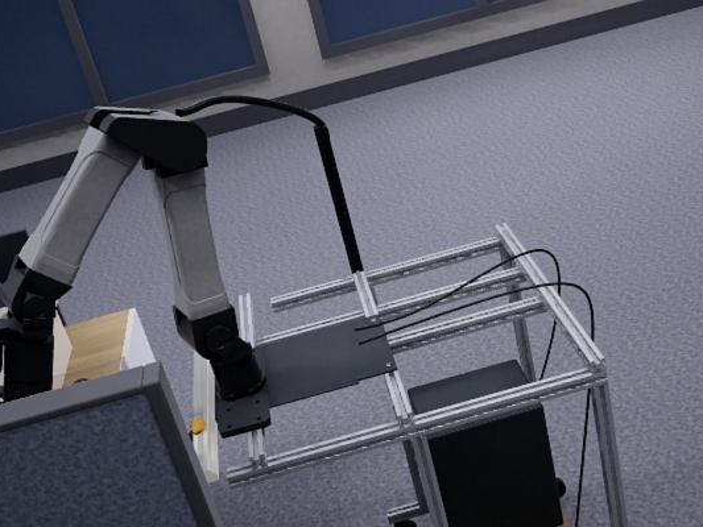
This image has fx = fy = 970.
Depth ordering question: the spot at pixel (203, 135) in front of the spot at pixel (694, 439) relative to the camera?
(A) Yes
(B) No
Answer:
A
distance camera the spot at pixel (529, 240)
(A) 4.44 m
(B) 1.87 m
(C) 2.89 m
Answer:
C
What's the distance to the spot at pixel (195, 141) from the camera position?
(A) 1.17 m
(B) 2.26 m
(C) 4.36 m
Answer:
A
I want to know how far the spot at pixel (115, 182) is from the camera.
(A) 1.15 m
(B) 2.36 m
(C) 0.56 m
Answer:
A
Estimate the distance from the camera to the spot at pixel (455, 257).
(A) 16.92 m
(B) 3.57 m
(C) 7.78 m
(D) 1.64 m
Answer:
D
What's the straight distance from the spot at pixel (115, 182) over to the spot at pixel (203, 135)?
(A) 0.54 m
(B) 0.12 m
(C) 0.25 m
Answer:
B
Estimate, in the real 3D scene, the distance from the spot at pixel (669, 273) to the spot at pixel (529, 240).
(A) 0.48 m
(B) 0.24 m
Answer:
A
